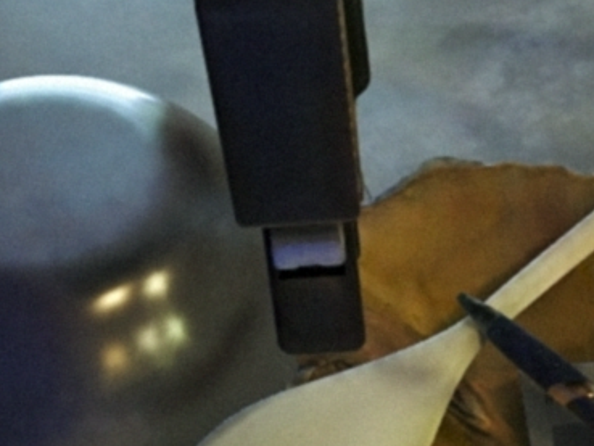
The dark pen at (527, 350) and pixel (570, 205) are 0.08 m apart.
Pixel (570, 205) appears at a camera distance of 0.48 m.
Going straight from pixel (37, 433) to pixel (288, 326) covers 0.14 m.
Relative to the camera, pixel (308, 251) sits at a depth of 0.30 m.
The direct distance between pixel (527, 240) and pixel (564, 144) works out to 0.10 m.
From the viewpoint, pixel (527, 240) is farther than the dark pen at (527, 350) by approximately 0.07 m.
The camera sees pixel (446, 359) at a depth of 0.42 m.
